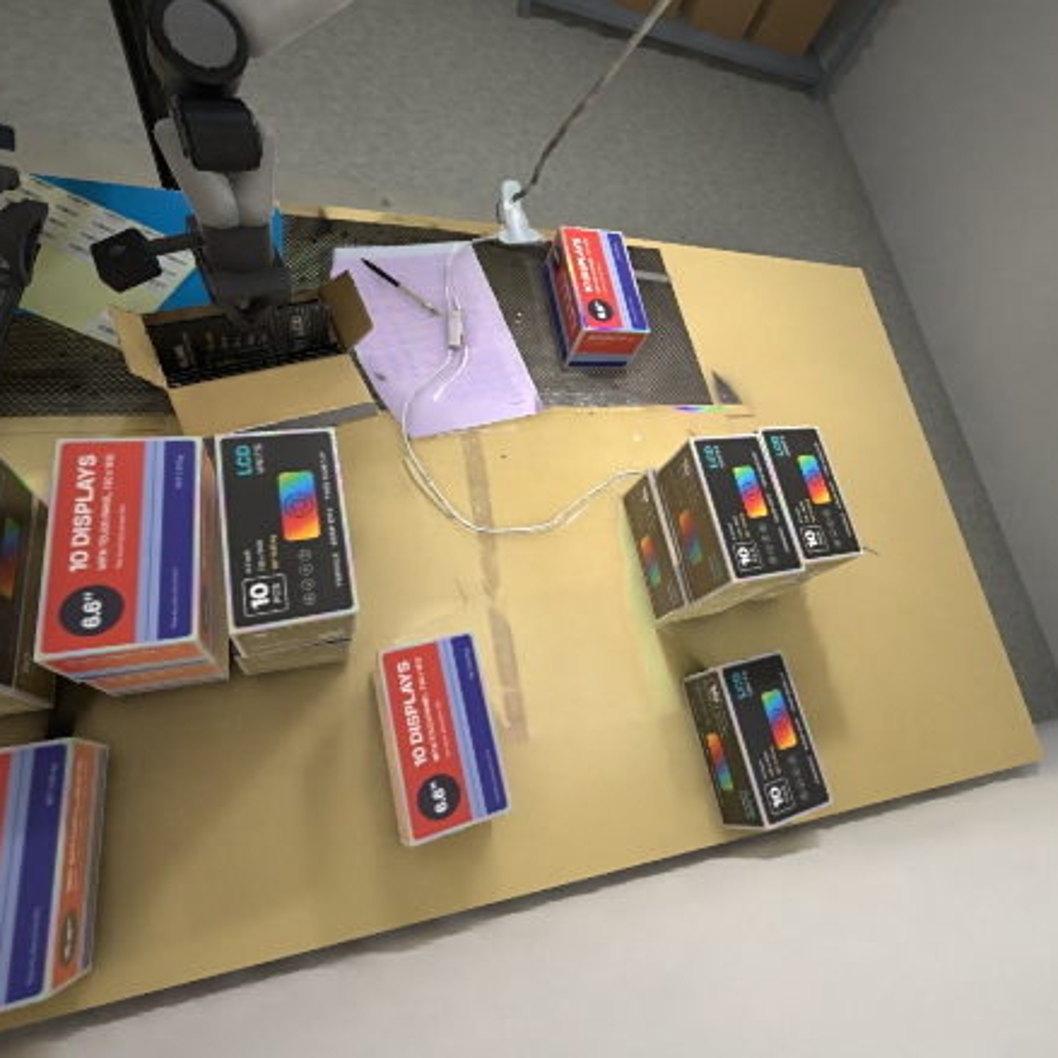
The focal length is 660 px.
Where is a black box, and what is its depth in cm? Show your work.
Position in the image: (295, 514)
Endpoints: (279, 431), (295, 648)
Span in the image = √((295 - 279)² + (648 - 431)²) = 218 px
True span ≈ 19.1 cm
Depth = focal length × true span / span in the image = 660 × 19.1 / 218 = 57.8 cm
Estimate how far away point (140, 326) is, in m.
0.662
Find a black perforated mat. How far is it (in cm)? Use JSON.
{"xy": [678, 384], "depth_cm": 103.1}
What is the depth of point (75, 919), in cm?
51.0
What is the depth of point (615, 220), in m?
2.227
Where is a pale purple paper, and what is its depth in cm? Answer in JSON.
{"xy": [473, 381], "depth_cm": 89.4}
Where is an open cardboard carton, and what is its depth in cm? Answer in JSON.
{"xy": [321, 386], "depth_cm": 70.0}
